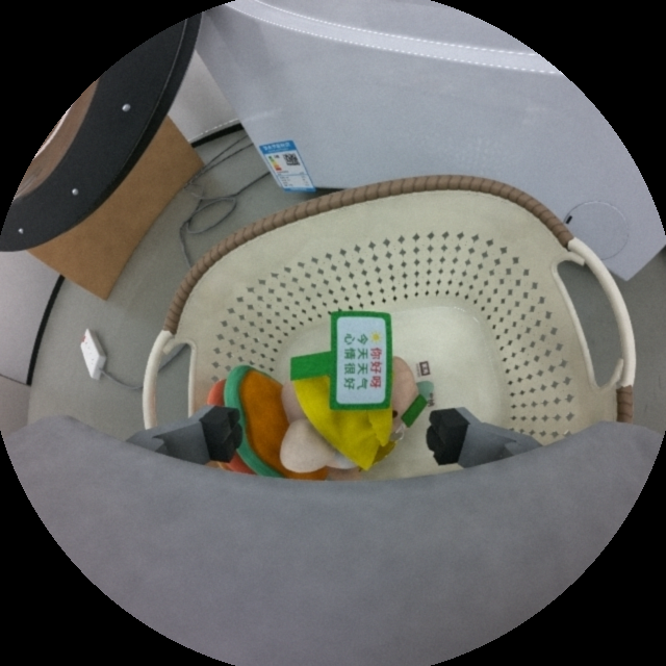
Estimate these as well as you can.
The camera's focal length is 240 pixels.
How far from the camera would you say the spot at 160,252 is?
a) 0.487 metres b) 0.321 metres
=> a
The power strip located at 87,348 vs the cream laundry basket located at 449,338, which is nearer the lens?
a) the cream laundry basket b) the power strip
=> a
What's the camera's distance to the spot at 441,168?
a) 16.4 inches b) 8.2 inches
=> b
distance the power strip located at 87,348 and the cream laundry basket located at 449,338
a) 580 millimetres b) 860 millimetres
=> b
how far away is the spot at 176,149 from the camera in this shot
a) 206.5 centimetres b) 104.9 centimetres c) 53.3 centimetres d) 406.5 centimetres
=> c
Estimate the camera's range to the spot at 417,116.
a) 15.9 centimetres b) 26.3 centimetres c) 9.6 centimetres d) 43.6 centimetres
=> a
